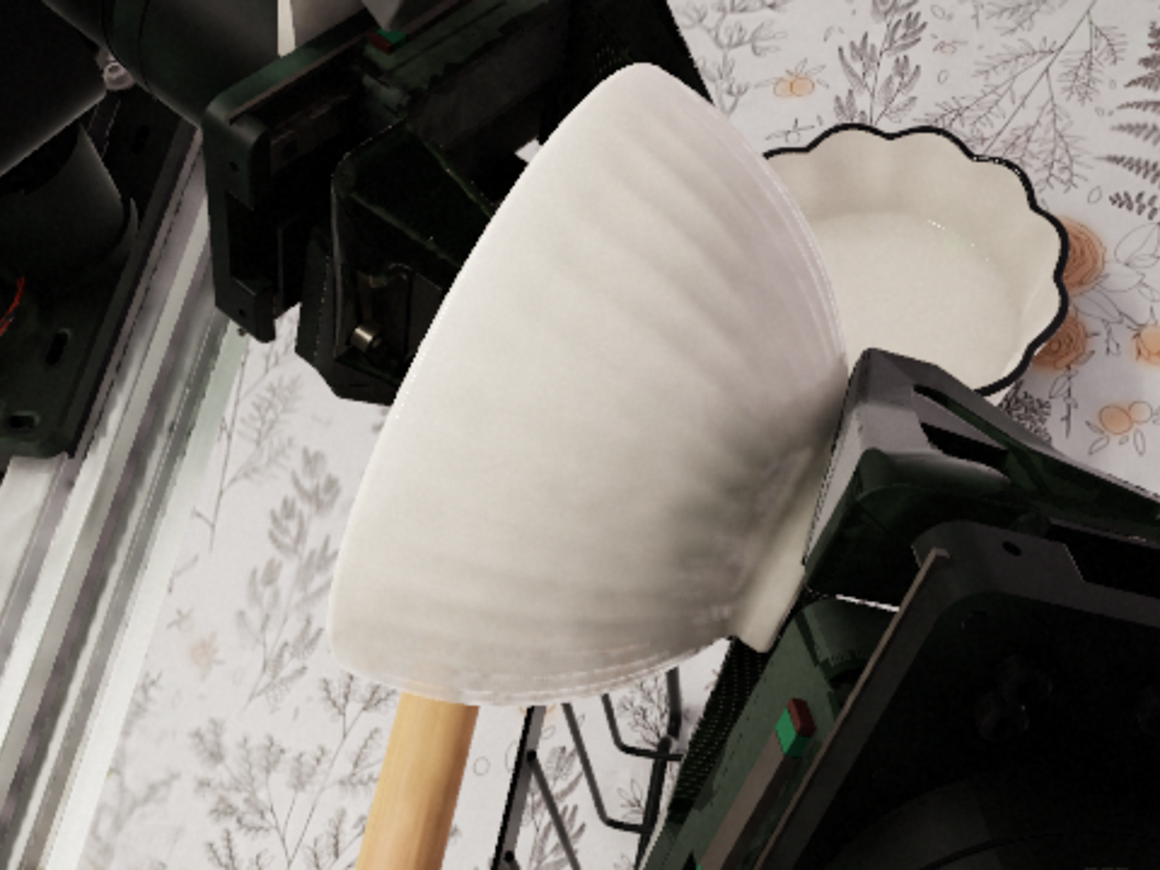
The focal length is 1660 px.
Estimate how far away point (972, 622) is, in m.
0.190
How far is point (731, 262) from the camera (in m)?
0.251
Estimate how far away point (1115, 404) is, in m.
0.631
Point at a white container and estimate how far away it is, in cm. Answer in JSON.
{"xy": [648, 399], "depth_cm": 24.1}
